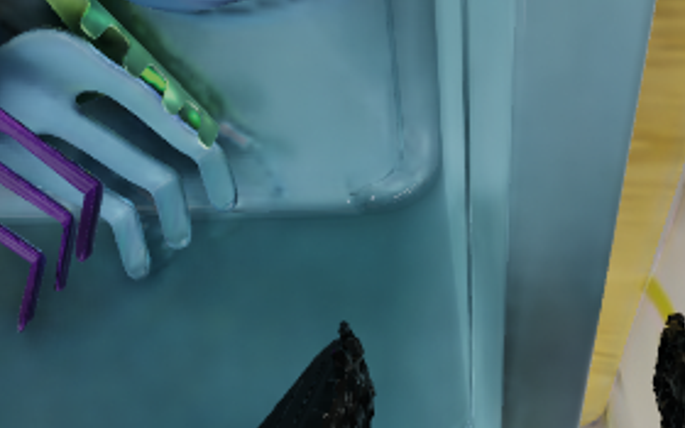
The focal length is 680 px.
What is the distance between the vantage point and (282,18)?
0.824 feet

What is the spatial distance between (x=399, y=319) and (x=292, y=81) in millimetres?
98

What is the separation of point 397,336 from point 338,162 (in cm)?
7.9

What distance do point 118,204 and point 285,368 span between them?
3.90 inches

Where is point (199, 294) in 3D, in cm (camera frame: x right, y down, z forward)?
(-5.3, 3.2, 28.3)

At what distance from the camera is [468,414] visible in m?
0.198

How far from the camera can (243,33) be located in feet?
0.843

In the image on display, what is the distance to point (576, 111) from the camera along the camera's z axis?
6.7 centimetres

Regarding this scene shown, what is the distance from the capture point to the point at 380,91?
0.265m

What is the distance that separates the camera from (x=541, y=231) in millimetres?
78

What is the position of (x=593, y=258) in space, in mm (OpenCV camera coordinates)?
(31, 5, 81)

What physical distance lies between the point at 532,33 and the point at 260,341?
21.5cm

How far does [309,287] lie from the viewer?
0.276m

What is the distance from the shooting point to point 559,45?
0.062m

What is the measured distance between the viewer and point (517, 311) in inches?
3.43

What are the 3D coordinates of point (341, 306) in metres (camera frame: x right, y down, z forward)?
(0.001, 0.036, 0.267)

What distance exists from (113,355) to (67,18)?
0.118 meters
